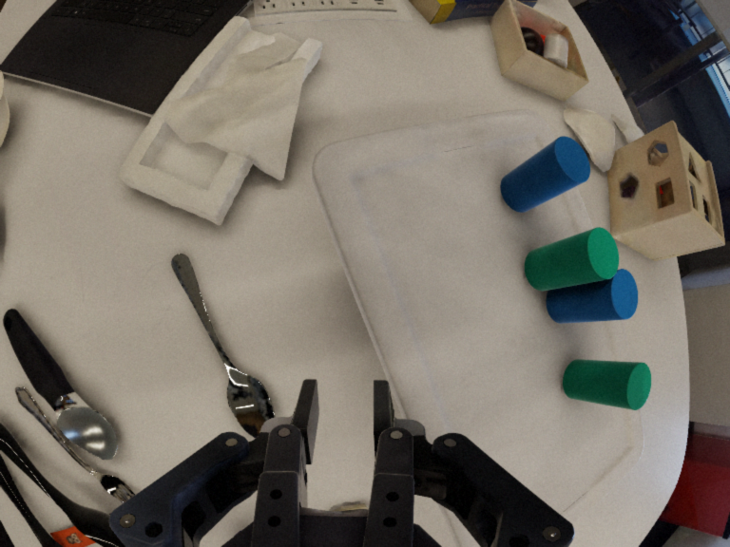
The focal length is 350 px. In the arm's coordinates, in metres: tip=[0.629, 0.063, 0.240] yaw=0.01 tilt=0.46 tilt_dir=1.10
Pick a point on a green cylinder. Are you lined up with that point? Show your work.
Green cylinder: pixel (546, 267)
Where the gripper would land: (318, 364)
Offset right in the picture: about 0.121 m
Offset up in the picture: about 0.068 m
Picture right, in the arm's axes = (cos(yaw), sin(yaw)) = (cos(0.01), sin(0.01)) = (1.000, 0.010)
Picture up, in the arm's axes = (-sin(yaw), cos(yaw)) = (-0.010, 1.000)
Move = offset right * picture right + offset up * picture up = 0.121 * (1.000, 0.010) + 0.068 * (-0.010, 1.000) = (0.120, 0.069) m
Goal = tip + move = (0.629, 0.063) + (0.120, 0.069) = (0.749, 0.132) m
Distance to move = sqrt(0.120^2 + 0.069^2) = 0.138 m
Lined up (within 0.02 m)? 0.138 >= 0.02, so no
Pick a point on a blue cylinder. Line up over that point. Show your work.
Blue cylinder: pixel (528, 191)
Where the gripper would land: (318, 364)
Offset right in the picture: about 0.110 m
Offset up in the picture: about 0.114 m
Picture right, in the arm's axes = (cos(yaw), sin(yaw)) = (cos(0.01), sin(0.01)) = (1.000, 0.010)
Picture up, in the arm's axes = (-sin(yaw), cos(yaw)) = (-0.010, 1.000)
Move = offset right * picture right + offset up * picture up = 0.110 * (1.000, 0.010) + 0.114 * (-0.010, 1.000) = (0.109, 0.115) m
Goal = tip + move = (0.629, 0.063) + (0.109, 0.115) = (0.738, 0.178) m
Distance to move = sqrt(0.109^2 + 0.115^2) = 0.158 m
Lined up before the move (within 0.02 m)? 0.158 >= 0.02, so no
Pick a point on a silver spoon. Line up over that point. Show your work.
Silver spoon: pixel (251, 416)
Where the gripper would land: (318, 364)
Offset right in the picture: about -0.059 m
Offset up in the picture: about -0.045 m
Picture right, in the arm's axes = (cos(yaw), sin(yaw)) = (cos(0.01), sin(0.01)) = (1.000, 0.010)
Picture up, in the arm's axes = (-sin(yaw), cos(yaw)) = (-0.010, 1.000)
Move = offset right * picture right + offset up * picture up = -0.059 * (1.000, 0.010) + (-0.045) * (-0.010, 1.000) = (-0.059, -0.046) m
Goal = tip + move = (0.629, 0.063) + (-0.059, -0.046) = (0.570, 0.017) m
Distance to move = sqrt((-0.059)^2 + (-0.046)^2) = 0.075 m
Lined up before the move (within 0.02 m)? 0.075 >= 0.02, so no
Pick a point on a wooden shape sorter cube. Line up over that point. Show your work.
Wooden shape sorter cube: pixel (657, 223)
Where the gripper would land: (318, 364)
Offset right in the picture: about 0.401 m
Offset up in the picture: about 0.146 m
Picture right, in the arm's axes = (cos(yaw), sin(yaw)) = (cos(0.01), sin(0.01)) = (1.000, 0.010)
Picture up, in the arm's axes = (-sin(yaw), cos(yaw)) = (-0.010, 1.000)
Move = offset right * picture right + offset up * picture up = 0.401 * (1.000, 0.010) + 0.146 * (-0.010, 1.000) = (0.400, 0.150) m
Goal = tip + move = (0.629, 0.063) + (0.400, 0.150) = (1.029, 0.213) m
Distance to move = sqrt(0.400^2 + 0.150^2) = 0.427 m
Lined up before the move (within 0.02 m)? 0.427 >= 0.02, so no
